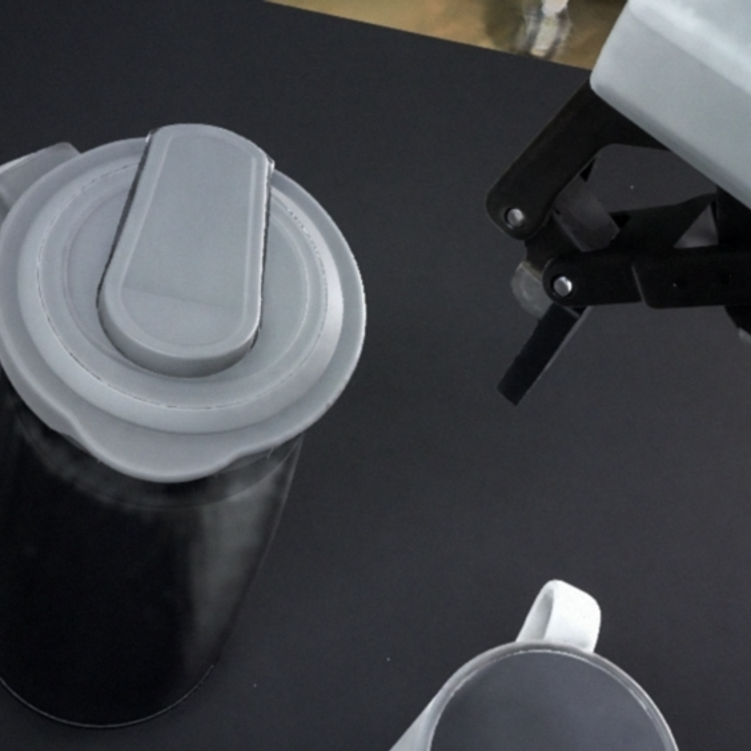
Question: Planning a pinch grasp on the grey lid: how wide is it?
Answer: 3.5 inches.

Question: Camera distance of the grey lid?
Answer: 11.5 inches.

